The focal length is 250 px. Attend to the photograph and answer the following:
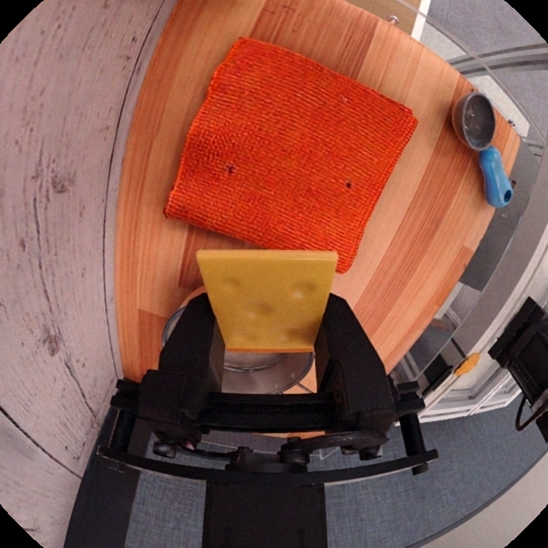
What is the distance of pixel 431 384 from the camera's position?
0.821ft

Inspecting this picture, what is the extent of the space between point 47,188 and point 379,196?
159mm

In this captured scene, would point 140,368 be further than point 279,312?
Yes

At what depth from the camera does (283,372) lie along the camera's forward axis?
18.1 cm

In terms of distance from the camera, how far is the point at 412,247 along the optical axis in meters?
0.146

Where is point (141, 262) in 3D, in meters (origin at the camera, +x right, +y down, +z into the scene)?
(-0.087, -0.008, 0.147)

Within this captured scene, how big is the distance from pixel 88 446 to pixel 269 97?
0.272 metres

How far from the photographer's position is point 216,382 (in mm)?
75

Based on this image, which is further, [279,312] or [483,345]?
[483,345]

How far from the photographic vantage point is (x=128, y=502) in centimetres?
10.7

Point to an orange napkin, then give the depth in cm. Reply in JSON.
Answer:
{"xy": [253, 153], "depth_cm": 11.2}

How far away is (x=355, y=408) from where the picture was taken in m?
0.054

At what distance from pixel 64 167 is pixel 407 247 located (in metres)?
0.191

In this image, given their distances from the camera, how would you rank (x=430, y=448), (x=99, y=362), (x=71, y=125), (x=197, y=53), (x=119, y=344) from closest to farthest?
(x=71, y=125)
(x=197, y=53)
(x=99, y=362)
(x=119, y=344)
(x=430, y=448)

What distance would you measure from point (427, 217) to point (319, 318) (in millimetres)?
111

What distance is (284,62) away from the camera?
87 mm

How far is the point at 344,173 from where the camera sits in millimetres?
117

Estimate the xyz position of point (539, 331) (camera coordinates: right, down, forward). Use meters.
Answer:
(0.296, 0.064, 0.153)

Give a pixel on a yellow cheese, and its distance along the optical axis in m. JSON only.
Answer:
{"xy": [253, 288], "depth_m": 0.071}
